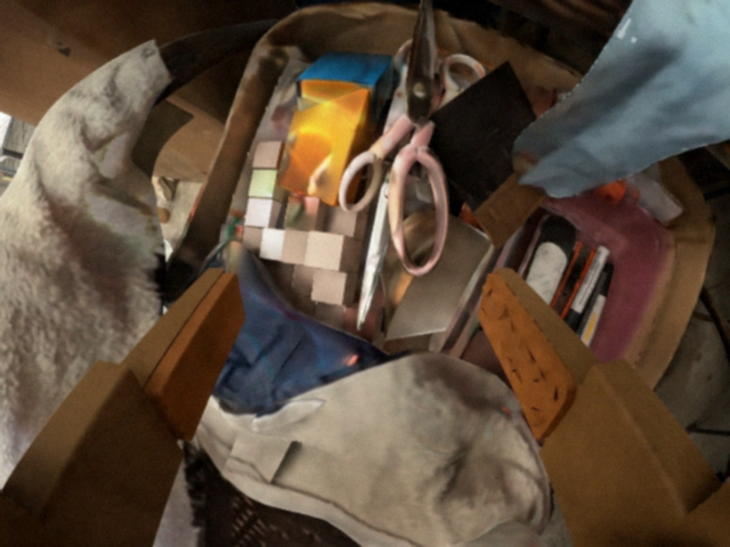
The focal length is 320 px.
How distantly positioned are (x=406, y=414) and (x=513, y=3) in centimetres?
20.0

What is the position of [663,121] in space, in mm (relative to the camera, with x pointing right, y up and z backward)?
(115, 59, -73)

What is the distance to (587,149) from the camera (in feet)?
0.412

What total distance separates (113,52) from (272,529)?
20.35 inches

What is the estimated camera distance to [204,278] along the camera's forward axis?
6.0cm

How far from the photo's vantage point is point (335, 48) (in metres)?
0.235

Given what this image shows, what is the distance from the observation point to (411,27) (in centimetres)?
20.9

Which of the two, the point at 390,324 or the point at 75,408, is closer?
the point at 75,408

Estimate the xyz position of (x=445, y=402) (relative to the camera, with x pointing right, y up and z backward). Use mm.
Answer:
(45, -72, -163)

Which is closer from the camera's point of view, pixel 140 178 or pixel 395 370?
pixel 395 370

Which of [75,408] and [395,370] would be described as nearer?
[75,408]

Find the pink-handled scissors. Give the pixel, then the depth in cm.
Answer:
(414,87), 18.6 cm

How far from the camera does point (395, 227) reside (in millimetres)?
195

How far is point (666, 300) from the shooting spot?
0.206 m

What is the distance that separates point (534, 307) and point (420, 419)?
125 millimetres

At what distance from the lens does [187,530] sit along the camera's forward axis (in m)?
0.142

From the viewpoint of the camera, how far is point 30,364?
0.400 ft

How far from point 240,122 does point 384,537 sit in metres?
0.342
